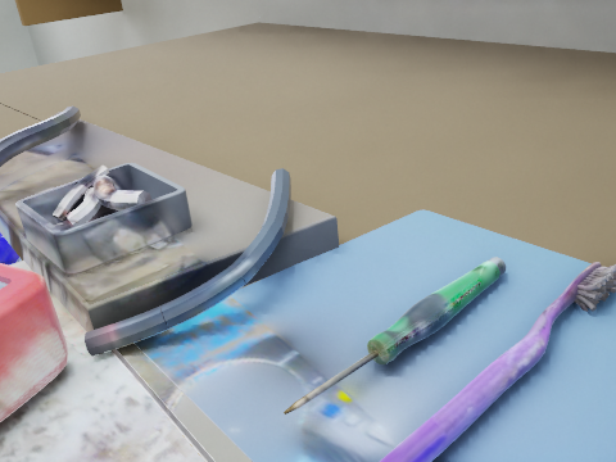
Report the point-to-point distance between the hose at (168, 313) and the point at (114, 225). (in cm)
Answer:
6.2 cm
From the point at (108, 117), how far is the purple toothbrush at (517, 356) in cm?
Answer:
53.3 cm
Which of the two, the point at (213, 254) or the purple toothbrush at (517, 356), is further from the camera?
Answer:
The point at (213, 254)
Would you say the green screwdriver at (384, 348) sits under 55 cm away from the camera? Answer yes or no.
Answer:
Yes
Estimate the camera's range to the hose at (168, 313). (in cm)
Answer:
27.2 cm
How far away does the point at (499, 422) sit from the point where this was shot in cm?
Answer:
21.4 cm
